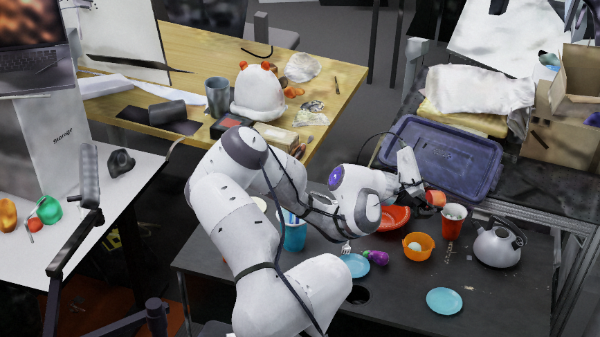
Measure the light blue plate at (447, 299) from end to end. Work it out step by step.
Physical span ≈ 9.9 cm
Edge pixels: (426, 301), (462, 301)
Span in pixels = 462 - 426 = 36 px
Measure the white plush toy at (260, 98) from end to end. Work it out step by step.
Physical span ≈ 20.6 cm
Edge pixels: (255, 121), (269, 62)
Span in pixels = √((269 - 255)² + (121 - 62)²) = 61 px
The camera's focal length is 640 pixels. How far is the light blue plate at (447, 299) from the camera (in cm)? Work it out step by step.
Distance = focal length · physical span / span in pixels = 640 · 9.9 / 36 = 176.0 cm
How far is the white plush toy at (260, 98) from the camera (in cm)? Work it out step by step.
Distance = focal length · physical span / span in pixels = 640 · 20.6 / 61 = 216.1 cm
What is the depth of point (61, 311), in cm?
259.1
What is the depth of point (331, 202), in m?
2.053
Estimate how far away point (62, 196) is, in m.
2.125
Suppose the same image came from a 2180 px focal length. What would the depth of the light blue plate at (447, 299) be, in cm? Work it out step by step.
Distance = focal length · physical span / span in pixels = 2180 · 9.9 / 36 = 599.5 cm
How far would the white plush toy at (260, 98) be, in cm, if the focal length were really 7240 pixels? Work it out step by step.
Distance = focal length · physical span / span in pixels = 7240 · 20.6 / 61 = 2445.0 cm
